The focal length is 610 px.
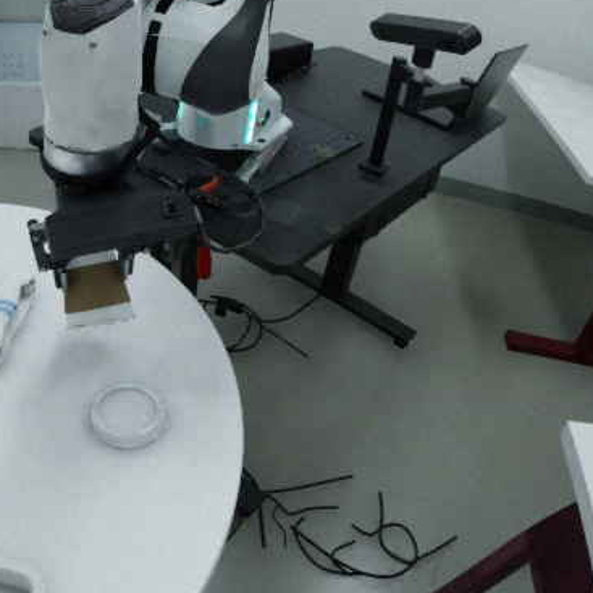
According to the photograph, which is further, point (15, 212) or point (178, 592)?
point (15, 212)

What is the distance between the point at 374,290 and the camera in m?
2.200

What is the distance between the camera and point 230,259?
2186 millimetres

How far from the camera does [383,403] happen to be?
70.15 inches

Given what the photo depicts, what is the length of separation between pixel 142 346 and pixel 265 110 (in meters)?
0.504

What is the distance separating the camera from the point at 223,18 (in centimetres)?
49.4

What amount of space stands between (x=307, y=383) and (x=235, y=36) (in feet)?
4.540

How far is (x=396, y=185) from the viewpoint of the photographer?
3.740 ft

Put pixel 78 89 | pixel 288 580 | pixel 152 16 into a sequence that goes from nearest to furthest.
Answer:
pixel 78 89 → pixel 152 16 → pixel 288 580

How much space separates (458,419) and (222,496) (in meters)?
1.326

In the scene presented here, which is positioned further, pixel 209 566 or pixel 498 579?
pixel 498 579

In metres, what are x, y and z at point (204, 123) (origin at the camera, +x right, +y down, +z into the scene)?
(-0.145, -0.288, 0.977)

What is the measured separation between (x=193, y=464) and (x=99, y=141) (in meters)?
0.346

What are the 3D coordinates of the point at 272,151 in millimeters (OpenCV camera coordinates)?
(-39, -258, 1066)

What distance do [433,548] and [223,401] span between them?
990 millimetres

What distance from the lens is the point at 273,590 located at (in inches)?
49.85

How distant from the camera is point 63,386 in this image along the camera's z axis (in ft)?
2.200

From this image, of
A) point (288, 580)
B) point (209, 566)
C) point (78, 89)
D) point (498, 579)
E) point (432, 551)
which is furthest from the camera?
point (432, 551)

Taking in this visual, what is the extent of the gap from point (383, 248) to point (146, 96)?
136.1 cm

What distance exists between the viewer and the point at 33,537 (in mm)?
518

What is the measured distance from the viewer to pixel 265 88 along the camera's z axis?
40.05 inches

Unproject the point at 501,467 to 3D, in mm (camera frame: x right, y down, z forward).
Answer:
(612, 481, 1673)

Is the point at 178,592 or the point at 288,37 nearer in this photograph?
the point at 178,592
